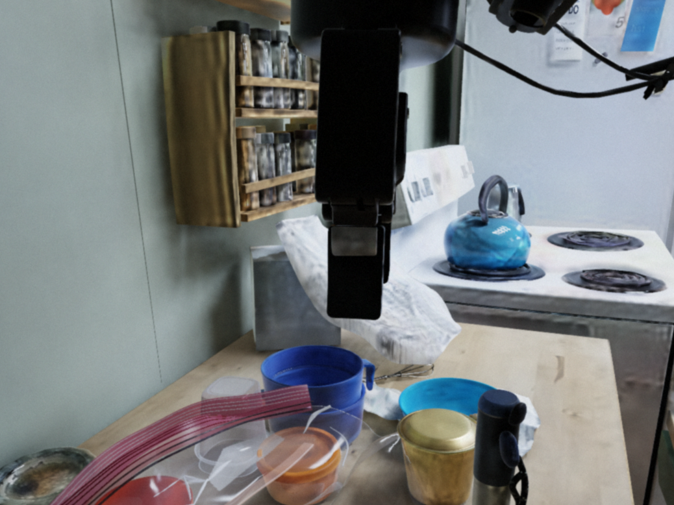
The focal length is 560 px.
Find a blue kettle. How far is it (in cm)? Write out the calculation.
Pixel: (474, 248)
Edge pixels: (443, 248), (513, 218)
Span in the image = √((513 − 443)² + (248 − 218)²) = 76 px
Actual span ≈ 16.4 cm
Distance = focal length × actual span / span in the image = 560 × 16.4 / 76 = 120.8 cm
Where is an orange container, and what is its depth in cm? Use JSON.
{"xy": [309, 477], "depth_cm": 47.2}
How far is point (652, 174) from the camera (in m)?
1.79
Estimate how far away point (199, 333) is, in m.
0.80
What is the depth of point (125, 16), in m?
0.61
